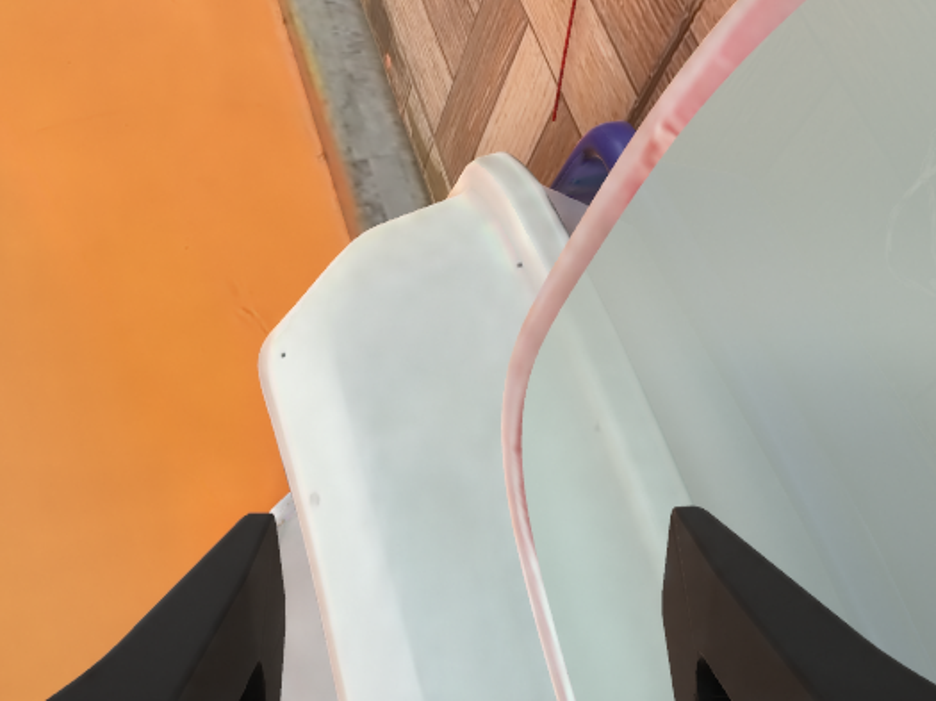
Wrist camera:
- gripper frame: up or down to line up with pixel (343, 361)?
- down
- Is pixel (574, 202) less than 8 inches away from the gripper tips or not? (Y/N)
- N
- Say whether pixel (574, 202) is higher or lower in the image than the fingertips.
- higher
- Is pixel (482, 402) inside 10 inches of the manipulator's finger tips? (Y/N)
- Y
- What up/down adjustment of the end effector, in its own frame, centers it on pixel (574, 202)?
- 3.2 inches down
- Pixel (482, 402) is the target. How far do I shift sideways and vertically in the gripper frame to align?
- 0.5 inches right, 4.1 inches down
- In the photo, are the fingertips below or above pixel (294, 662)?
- above
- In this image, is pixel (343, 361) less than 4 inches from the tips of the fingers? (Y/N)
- N
